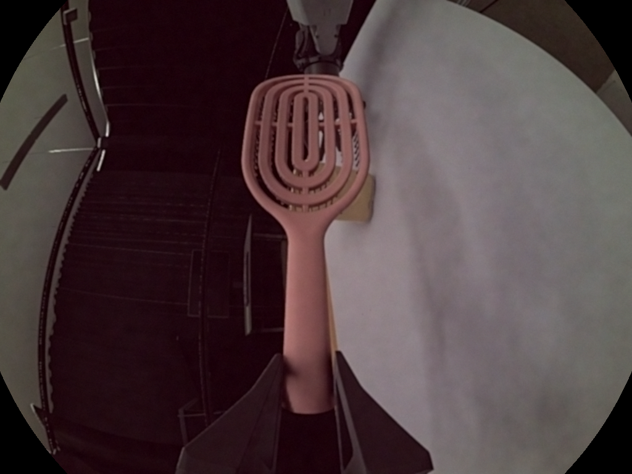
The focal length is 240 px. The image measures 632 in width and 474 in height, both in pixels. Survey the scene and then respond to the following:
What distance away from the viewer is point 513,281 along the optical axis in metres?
0.141

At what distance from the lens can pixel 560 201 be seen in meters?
0.104

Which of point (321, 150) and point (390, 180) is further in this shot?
point (321, 150)

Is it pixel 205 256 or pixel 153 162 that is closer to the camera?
pixel 205 256

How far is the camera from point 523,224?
136 millimetres

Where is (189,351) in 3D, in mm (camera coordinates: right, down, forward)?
(-705, 639, 1085)

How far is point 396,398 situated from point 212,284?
170.3cm

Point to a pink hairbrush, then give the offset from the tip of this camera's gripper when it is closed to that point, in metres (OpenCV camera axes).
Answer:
(308,323), offset (0.000, -0.022, -0.002)

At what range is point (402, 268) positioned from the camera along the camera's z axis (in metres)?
0.280

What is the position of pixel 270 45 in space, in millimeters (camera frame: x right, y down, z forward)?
(-265, -1121, 1049)

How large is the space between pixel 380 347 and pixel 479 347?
0.162 metres

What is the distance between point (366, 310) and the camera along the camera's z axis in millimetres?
347

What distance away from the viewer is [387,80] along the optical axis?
1.017ft

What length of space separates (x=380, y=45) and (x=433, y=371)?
0.507 m

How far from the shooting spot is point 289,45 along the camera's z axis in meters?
1.063

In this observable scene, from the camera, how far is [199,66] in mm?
1091

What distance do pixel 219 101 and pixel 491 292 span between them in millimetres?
1759

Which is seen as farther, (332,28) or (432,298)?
(332,28)
